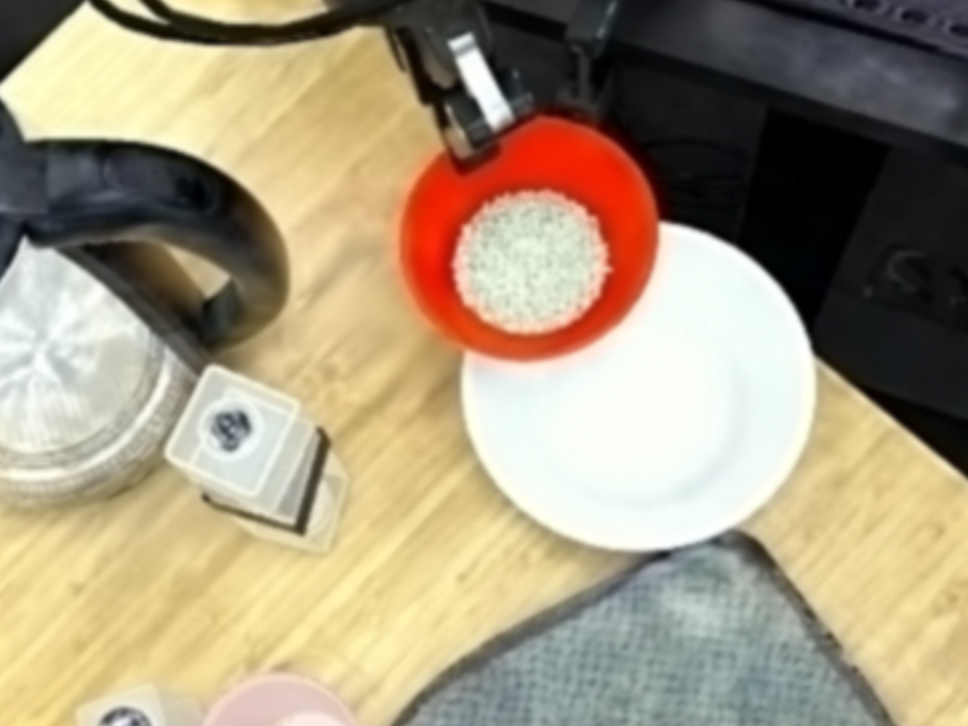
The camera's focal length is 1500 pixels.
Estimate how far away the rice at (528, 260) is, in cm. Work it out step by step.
Physical size ≈ 6.7 cm
Edges: (474, 216), (588, 308)
Size in the image = √((588 − 474)² + (308 − 216)²) = 146 px
Distance from the camera = focal length × physical size ÷ size in the image = 1500 × 6.7 ÷ 146 = 68.8 cm
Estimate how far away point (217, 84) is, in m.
0.828
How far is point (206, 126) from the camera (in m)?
0.822
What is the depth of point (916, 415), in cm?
141.9
